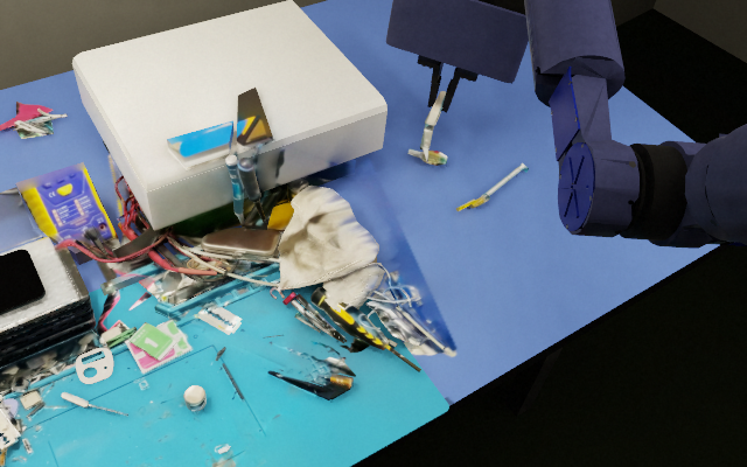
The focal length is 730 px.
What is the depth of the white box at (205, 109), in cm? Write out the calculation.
Physical size ≈ 27.8 cm
Edges: (106, 146), (347, 58)
Apparent size = √((347 − 106)² + (146 − 58)²) = 257 px
Distance = focal length × physical size ÷ apparent size = 730 × 27.8 ÷ 257 = 79.0 cm
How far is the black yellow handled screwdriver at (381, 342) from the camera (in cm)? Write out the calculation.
Physical size ≈ 12.9 cm
Edges: (313, 291), (419, 371)
Apparent size = √((419 − 313)² + (371 − 291)²) = 133 px
Distance = focal length × physical size ÷ apparent size = 730 × 12.9 ÷ 133 = 70.8 cm
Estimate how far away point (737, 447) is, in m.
1.499
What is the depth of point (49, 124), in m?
0.877
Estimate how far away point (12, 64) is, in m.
1.146
